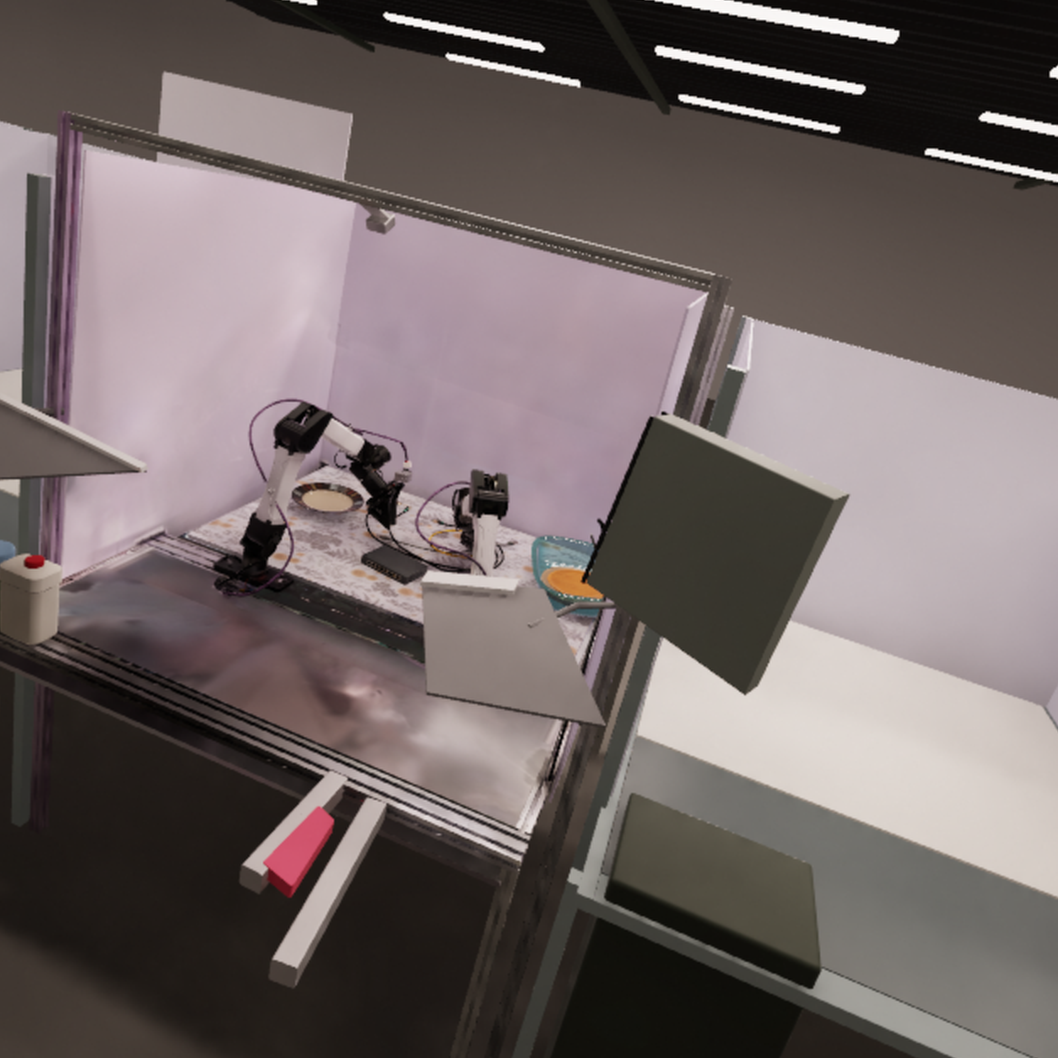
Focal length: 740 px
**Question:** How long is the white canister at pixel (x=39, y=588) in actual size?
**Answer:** around 0.18 m

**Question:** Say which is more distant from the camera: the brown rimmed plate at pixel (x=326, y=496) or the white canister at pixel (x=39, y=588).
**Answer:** the brown rimmed plate

